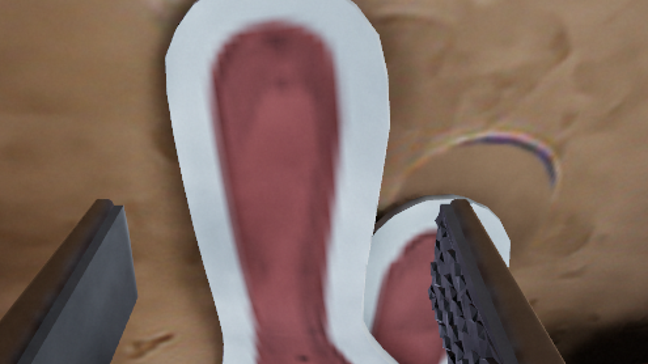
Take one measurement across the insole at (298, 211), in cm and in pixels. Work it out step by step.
Physical span ≈ 5.3 cm
Endpoints: (193, 227), (378, 200)
Apparent span = √((378 − 193)² + (227 − 200)²) = 187 px
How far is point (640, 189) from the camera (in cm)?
21.0
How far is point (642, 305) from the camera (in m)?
0.250
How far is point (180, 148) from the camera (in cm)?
15.2
